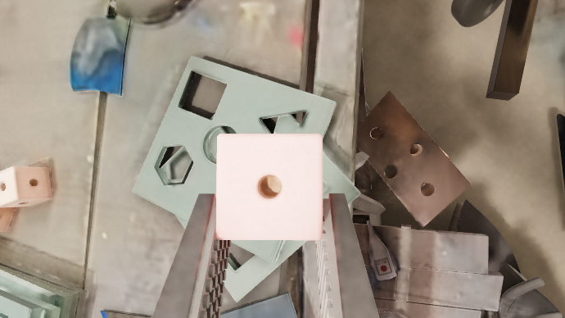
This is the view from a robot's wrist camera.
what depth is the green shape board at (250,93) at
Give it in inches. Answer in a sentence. Its depth is about 10 in.
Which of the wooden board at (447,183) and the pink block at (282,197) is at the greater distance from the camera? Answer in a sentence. The wooden board is further away.
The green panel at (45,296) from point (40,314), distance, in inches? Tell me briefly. Close to 1 in.
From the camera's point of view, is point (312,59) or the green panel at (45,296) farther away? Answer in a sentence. Point (312,59) is deeper.
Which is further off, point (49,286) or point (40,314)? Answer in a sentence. Point (49,286) is the farther one.
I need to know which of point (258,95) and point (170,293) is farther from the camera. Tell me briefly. Point (258,95), by depth.
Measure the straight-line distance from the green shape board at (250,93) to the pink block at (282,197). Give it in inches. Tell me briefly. About 7 in apart.
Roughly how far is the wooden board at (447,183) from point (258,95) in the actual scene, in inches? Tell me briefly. About 14 in, straight-line.
